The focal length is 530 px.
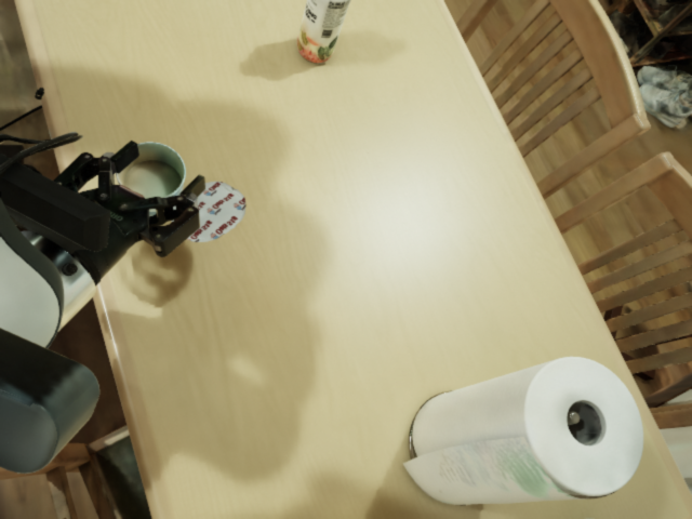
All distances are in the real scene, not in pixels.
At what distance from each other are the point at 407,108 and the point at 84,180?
0.567 meters

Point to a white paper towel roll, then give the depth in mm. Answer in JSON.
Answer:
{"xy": [496, 416], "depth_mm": 550}

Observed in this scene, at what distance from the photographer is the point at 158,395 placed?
0.693m

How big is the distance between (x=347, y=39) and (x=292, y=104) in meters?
0.185

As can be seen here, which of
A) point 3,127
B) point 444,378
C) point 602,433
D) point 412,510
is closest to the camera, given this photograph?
point 602,433

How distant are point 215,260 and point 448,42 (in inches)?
24.71

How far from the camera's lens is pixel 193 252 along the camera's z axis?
0.768m

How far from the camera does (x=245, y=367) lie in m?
0.733

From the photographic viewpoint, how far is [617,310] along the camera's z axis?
1.819m

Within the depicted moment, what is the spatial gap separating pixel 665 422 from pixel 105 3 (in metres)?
1.263

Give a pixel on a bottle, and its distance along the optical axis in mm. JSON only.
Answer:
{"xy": [318, 24], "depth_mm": 849}

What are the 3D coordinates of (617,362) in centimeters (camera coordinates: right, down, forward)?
(45.3, 17.2, 88.9)

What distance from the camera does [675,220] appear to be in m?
0.972

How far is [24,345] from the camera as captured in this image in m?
0.200

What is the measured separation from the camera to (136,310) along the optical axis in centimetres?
72.2

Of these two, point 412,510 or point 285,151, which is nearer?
point 412,510

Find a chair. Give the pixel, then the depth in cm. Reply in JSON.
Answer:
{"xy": [607, 55], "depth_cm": 100.4}

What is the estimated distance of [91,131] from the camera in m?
0.790

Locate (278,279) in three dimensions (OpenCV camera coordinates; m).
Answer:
(-0.100, 0.029, 0.787)

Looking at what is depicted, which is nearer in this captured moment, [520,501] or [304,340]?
[520,501]
